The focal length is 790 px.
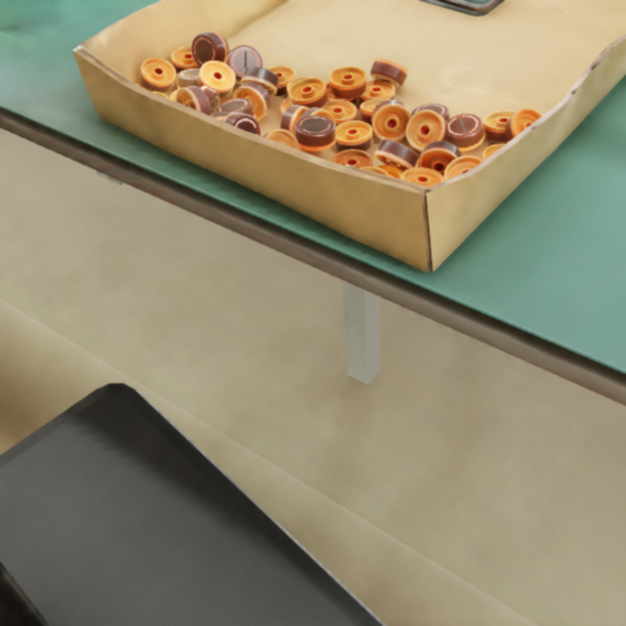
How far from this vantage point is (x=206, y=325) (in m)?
1.445

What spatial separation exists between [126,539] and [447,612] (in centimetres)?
44.8

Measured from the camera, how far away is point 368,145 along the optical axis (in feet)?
1.728

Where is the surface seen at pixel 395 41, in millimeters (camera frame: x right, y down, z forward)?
(67, -219, 634)

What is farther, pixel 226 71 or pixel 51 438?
pixel 51 438

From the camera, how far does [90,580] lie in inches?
33.32

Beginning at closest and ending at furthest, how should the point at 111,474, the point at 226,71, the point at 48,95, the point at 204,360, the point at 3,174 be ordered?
the point at 226,71
the point at 48,95
the point at 111,474
the point at 204,360
the point at 3,174

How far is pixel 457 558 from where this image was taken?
1.099 metres

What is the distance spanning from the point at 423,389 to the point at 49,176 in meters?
1.031

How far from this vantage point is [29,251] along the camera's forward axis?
1625 millimetres

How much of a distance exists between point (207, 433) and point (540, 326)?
36.39 inches

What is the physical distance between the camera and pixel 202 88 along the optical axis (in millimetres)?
550

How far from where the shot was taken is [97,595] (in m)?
0.834

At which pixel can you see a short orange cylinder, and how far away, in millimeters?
(341, 77), 559 millimeters

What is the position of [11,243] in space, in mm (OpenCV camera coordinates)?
(-632, -147, 1649)

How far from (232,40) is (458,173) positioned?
0.916 feet

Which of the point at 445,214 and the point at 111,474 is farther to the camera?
the point at 111,474

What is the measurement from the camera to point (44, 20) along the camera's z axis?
0.719 meters
